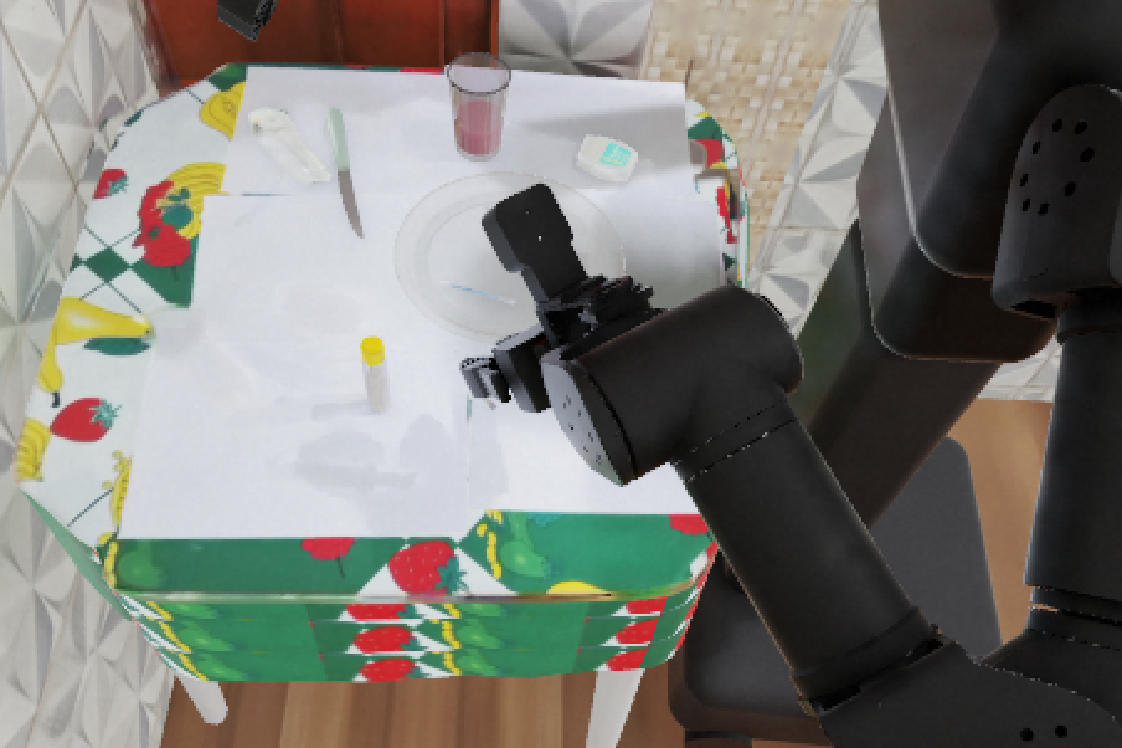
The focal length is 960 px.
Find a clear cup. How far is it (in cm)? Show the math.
Position in the image: (477, 88)
Edges: (479, 52), (479, 160)
Span in the image = 160 − 52 = 108 px
Physical span ≈ 11.3 cm
Distance = focal length × physical span ÷ span in the image = 960 × 11.3 ÷ 108 = 100.4 cm
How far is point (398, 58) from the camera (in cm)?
124.6
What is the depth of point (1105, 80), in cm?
52.6
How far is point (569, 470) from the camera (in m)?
0.88
